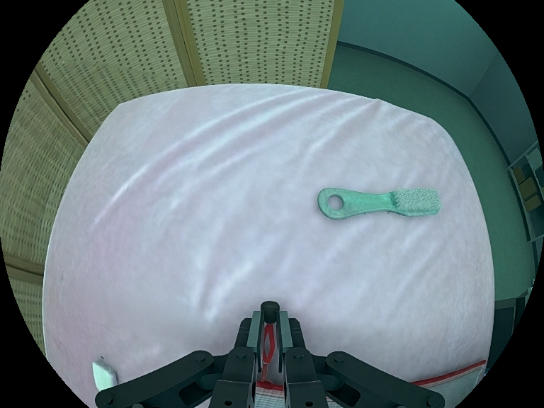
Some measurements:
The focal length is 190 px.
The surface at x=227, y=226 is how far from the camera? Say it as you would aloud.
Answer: one hundred sixty-three millimetres
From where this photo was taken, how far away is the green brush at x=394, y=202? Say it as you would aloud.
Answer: one hundred sixty-nine millimetres
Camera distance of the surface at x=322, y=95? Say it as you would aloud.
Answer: two hundred forty-nine millimetres
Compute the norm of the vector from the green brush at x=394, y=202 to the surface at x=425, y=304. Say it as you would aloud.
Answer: one hundred sixteen millimetres
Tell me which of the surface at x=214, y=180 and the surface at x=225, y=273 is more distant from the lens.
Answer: the surface at x=214, y=180
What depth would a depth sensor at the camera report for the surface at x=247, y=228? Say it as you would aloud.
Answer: one hundred sixty-three millimetres
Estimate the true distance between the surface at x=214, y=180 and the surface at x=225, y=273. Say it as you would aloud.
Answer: ninety millimetres
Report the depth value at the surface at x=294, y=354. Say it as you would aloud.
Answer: sixty-five millimetres
